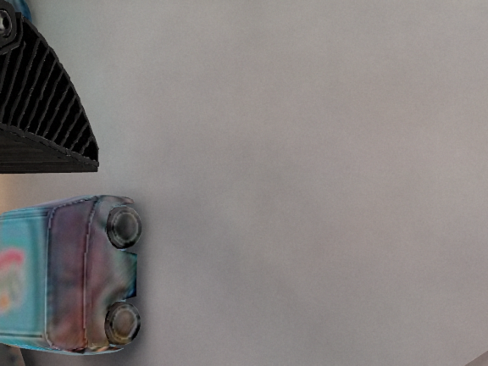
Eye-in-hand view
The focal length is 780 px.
pixel (x=118, y=299) offset from gripper (L/R)	1.3 centimeters right.
pixel (x=95, y=352) lateral offset from jaws	0.8 centimeters right.
claw tip to pixel (x=123, y=345) distance	2.7 centimeters.
